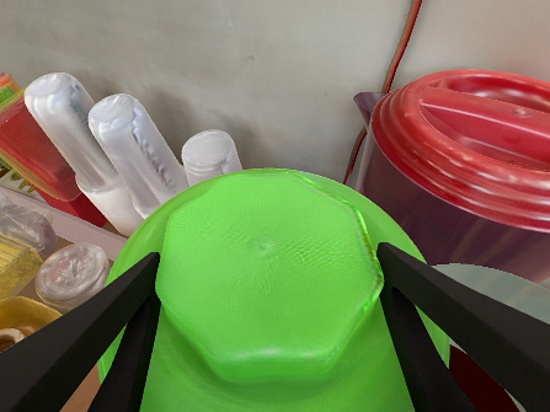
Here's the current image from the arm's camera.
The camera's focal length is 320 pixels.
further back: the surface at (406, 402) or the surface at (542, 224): The surface at (542, 224).
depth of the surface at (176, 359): 4.2 in.
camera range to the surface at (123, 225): 19.5 in.
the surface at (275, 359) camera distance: 3.6 in.
